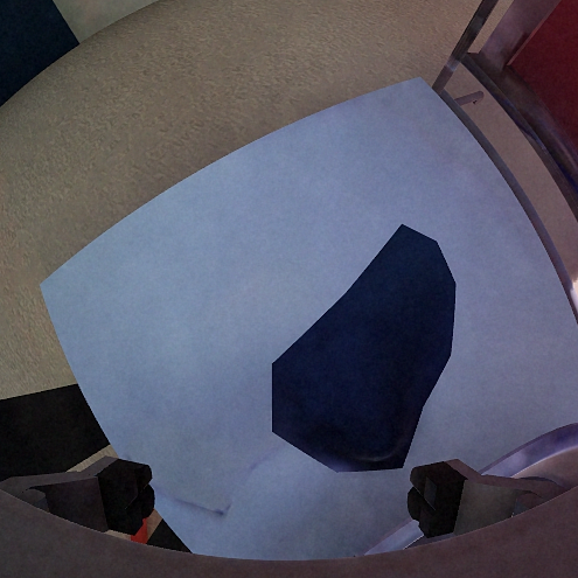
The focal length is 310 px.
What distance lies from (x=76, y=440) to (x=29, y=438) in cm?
11.1

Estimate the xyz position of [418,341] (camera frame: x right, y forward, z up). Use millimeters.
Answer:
(105, 235, -43)

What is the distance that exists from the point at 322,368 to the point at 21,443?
45.2cm

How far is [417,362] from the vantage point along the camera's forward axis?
0.23m

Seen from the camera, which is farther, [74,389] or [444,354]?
[74,389]

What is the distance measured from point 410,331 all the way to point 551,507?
215 millimetres

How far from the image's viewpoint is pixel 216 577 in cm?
2.5

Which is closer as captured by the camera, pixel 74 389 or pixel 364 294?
pixel 364 294

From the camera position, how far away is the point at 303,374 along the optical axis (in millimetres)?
234

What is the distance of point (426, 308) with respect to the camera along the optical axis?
0.24m

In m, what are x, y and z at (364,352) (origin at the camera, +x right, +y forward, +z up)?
(0.058, 0.228, -0.048)

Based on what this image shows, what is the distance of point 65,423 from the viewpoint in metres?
0.41

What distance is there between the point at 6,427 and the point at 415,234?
1.869 feet

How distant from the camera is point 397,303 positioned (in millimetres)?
243

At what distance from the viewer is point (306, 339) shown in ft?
0.79

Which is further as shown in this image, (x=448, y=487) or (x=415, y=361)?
(x=415, y=361)

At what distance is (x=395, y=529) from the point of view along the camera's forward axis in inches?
4.91
